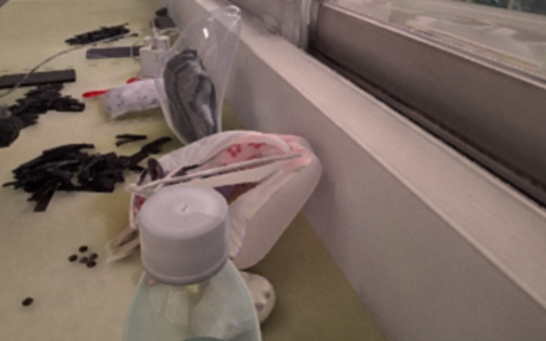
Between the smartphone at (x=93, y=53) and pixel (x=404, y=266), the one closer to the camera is pixel (x=404, y=266).
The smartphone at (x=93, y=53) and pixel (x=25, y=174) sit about 0.565 meters from each other.
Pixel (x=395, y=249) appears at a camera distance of 0.336 meters.
